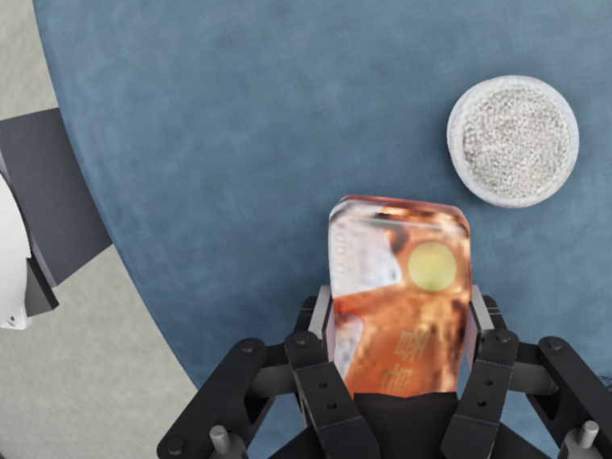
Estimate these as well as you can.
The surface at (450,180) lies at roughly 20.5 cm from the camera.
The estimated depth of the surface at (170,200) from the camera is 24.2 cm.
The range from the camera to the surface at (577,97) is 17.3 cm.
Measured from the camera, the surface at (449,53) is 18.1 cm away.
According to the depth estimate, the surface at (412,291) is 15.6 cm from the camera.
